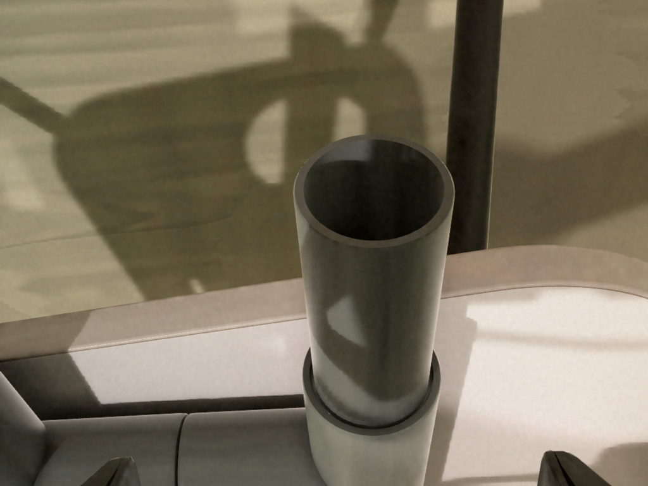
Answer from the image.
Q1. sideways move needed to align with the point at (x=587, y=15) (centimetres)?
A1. right by 14.7 centimetres

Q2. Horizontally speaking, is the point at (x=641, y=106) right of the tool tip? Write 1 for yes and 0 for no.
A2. 1

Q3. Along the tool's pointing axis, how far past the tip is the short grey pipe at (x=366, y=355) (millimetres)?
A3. approximately 38 millimetres

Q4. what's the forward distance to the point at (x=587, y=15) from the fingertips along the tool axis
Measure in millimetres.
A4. approximately 340 millimetres

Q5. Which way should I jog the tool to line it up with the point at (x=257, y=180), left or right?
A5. left

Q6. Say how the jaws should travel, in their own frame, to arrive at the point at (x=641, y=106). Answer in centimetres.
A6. right by 20.1 centimetres, then down by 5.3 centimetres, then forward by 36.8 centimetres

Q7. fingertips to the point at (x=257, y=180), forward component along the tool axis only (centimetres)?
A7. approximately 38.2 centimetres

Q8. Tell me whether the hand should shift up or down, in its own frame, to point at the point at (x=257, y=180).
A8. down

